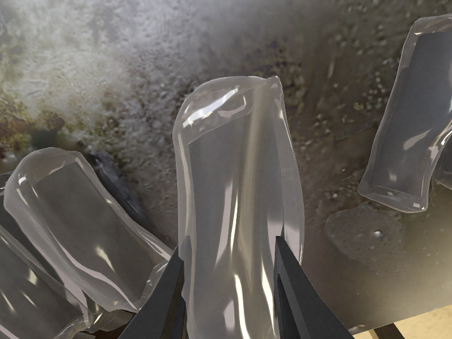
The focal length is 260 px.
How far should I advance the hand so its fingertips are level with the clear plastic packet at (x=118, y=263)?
4cm
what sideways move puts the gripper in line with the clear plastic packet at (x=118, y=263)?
left: 9cm
